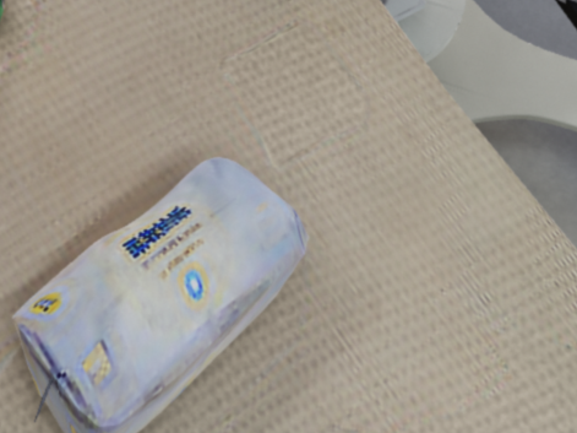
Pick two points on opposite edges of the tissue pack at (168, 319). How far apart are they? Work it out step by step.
Physical span ≈ 12.2 cm
Opposite edges: (93, 244), (210, 361)
Span in pixels = √((210 - 93)² + (361 - 244)²) = 165 px
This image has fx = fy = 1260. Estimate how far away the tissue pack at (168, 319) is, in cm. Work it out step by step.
Distance from the camera = focal length · physical span / span in pixels = 1260 · 12.2 / 165 = 93.2 cm
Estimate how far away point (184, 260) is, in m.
0.897
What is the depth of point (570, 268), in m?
1.000
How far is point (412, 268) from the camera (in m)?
0.999
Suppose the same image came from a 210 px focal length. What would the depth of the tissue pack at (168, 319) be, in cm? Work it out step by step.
Distance from the camera = focal length · physical span / span in pixels = 210 · 12.2 / 165 = 15.5 cm
